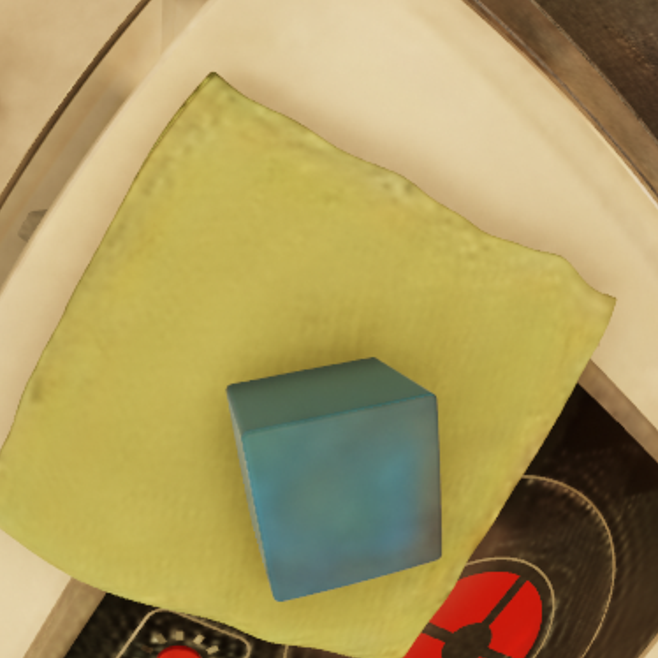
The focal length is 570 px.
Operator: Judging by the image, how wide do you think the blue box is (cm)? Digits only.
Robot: 3.0
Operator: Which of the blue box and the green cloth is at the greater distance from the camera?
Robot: green cloth
